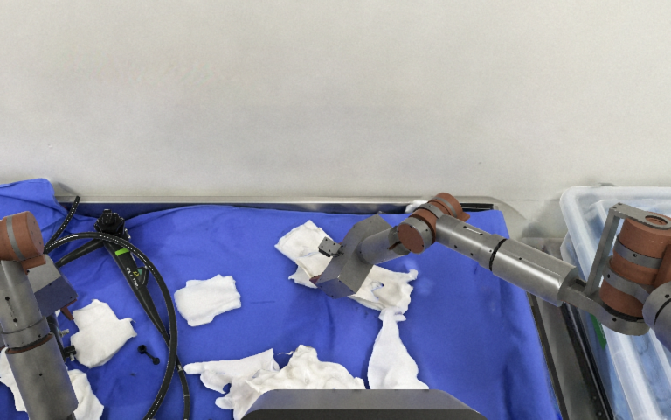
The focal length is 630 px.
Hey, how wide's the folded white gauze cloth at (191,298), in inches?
4.5 inches
